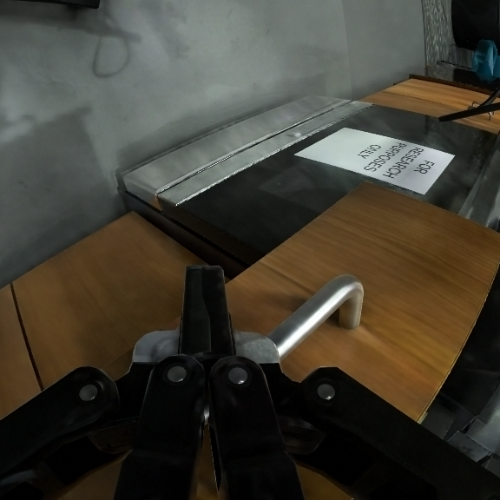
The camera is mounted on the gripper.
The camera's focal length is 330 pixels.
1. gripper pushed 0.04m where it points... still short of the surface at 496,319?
Yes.
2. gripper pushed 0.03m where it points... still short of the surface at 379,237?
Yes.
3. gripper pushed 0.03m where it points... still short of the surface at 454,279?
No.
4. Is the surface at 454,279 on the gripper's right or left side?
Right!
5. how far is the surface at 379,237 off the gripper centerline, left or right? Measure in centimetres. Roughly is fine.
Around 10cm to the right.
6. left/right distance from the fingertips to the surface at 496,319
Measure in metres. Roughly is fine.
For the surface at 496,319: 0.30m to the right.
